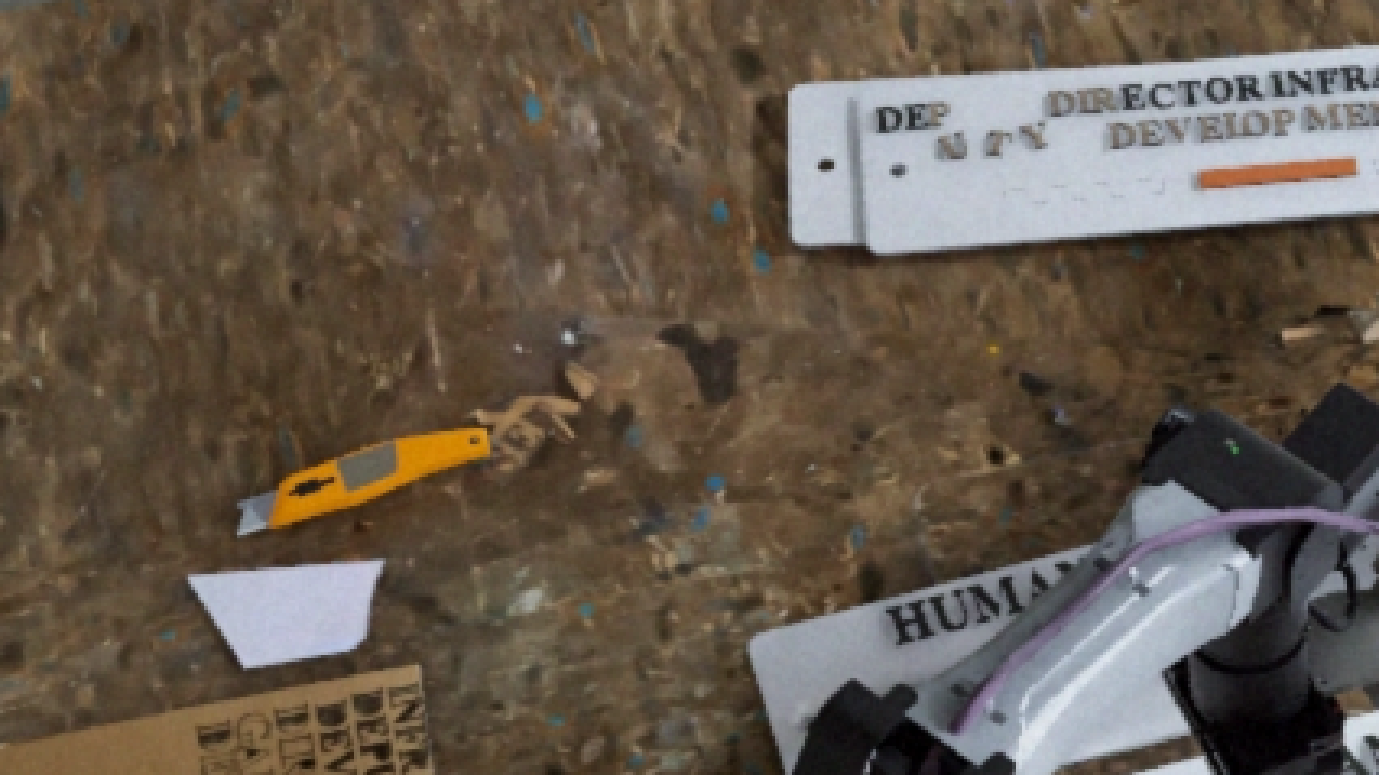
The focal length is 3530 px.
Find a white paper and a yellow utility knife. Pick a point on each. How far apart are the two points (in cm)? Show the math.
White paper: at (309, 614), depth ~ 195.2 cm
Yellow utility knife: at (384, 475), depth ~ 199.1 cm
Offset in the image plane ~ 8.5 cm
Depth offset = 199.1 - 195.2 = 3.9 cm
Straight-line distance = sqrt(offset in the image plane**2 + depth offset**2) = sqrt(8.5**2 + 3.9**2) = 9.4 cm
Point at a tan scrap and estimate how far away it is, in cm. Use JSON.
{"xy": [527, 436], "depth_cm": 201.3}
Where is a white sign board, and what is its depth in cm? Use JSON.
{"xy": [809, 105], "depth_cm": 213.4}
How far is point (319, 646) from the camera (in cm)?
194.0
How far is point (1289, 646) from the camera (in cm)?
162.8
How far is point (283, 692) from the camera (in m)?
1.918
